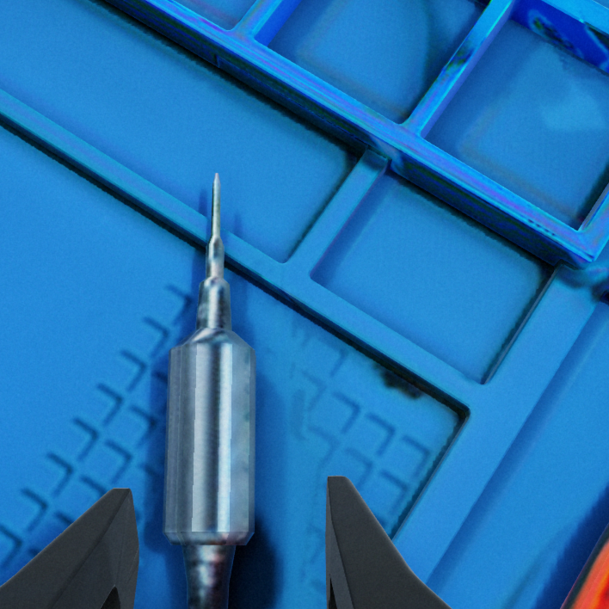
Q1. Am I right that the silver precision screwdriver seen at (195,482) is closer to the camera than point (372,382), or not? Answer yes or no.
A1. yes

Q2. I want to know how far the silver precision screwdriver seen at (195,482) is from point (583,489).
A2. It's about 0.072 m.

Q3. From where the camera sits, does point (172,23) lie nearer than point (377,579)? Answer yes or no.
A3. no

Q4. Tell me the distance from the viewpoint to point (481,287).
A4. Looks like 0.166 m.

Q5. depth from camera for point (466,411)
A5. Roughly 0.157 m from the viewpoint.

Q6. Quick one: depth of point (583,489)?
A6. About 0.155 m.

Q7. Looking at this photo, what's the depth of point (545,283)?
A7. About 0.166 m from the camera.

